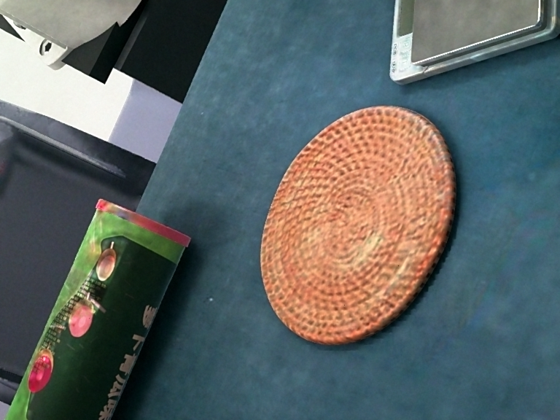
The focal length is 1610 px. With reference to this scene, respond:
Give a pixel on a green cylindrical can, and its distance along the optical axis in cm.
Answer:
(100, 274), 109.6 cm

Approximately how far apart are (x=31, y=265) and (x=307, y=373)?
0.418 meters

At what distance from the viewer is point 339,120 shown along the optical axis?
1.067 meters

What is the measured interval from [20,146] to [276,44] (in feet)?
0.945

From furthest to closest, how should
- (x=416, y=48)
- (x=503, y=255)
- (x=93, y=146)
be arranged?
(x=93, y=146) > (x=416, y=48) > (x=503, y=255)

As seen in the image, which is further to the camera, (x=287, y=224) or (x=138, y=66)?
(x=138, y=66)

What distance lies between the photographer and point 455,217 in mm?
977

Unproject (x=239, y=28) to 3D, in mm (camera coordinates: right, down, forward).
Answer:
(-30, -133, 1186)

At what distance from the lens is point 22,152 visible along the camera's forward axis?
1334 mm

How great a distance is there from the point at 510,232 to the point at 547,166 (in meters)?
0.044

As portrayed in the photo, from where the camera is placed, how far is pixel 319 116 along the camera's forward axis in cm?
109.4

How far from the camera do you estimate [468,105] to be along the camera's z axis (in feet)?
3.288

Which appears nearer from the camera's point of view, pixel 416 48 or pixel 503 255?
pixel 503 255

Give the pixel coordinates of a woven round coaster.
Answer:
(340, 192)

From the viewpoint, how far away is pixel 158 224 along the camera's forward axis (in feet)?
3.603

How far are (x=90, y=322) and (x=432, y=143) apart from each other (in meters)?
0.269

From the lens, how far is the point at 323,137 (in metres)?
1.073

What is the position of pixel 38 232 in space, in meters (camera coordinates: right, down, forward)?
(-0.204, 0.019, 1.361)

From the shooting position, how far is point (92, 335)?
1.092 meters
